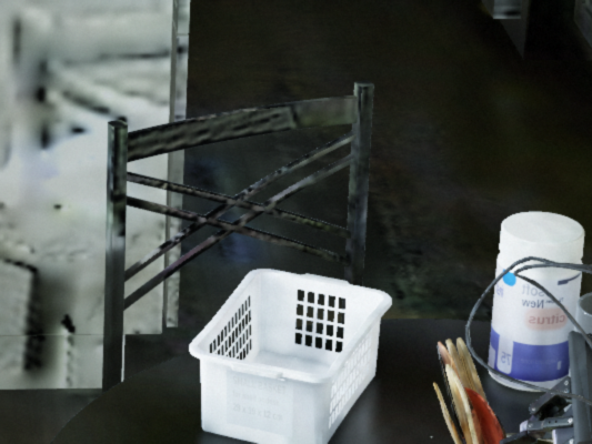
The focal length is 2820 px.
- the white plastic basket at [293, 376] z-depth (m): 3.37
- measured depth of pixel [127, 387] (m): 3.57
- depth reading for the black chair at [136, 145] (m): 4.08
- point-to-point distance pixel [521, 304]–the black chair at [136, 145] (m): 0.75
